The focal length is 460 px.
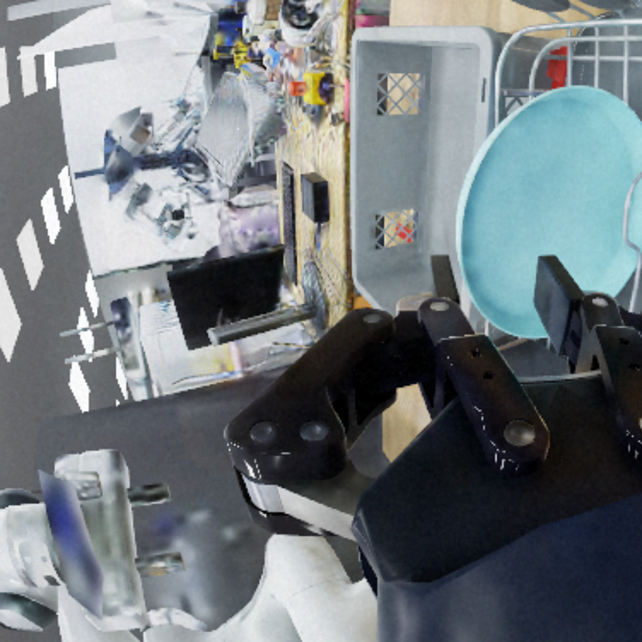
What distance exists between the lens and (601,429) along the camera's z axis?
76 millimetres

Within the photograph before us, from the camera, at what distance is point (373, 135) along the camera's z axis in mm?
608

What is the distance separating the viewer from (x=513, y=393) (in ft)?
0.271

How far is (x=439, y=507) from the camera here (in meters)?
0.071

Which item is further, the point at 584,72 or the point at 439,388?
the point at 584,72

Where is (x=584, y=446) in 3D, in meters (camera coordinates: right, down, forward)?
(0.046, 0.025, 0.073)

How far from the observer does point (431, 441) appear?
85 mm

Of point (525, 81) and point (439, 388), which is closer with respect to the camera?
point (439, 388)

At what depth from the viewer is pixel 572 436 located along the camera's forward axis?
77 mm

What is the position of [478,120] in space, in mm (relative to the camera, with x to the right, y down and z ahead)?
(132, -170, 349)

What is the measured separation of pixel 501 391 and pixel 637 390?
28mm

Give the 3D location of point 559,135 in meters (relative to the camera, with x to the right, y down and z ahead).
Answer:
(0.158, -0.122, 0.261)

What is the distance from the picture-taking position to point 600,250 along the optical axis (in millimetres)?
314

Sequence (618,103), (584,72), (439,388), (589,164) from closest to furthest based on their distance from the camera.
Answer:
(439,388)
(618,103)
(589,164)
(584,72)

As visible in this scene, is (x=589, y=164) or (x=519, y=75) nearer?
(x=589, y=164)

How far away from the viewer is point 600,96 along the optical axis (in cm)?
23.9

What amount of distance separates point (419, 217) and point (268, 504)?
66.7cm

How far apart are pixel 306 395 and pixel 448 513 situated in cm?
3.8

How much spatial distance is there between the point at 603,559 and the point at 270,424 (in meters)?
0.065

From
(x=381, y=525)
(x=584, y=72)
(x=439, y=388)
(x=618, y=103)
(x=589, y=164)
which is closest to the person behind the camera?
(x=381, y=525)

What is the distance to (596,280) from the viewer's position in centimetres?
32.7

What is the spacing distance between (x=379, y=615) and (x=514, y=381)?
5.1 centimetres

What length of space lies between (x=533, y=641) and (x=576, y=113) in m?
0.319
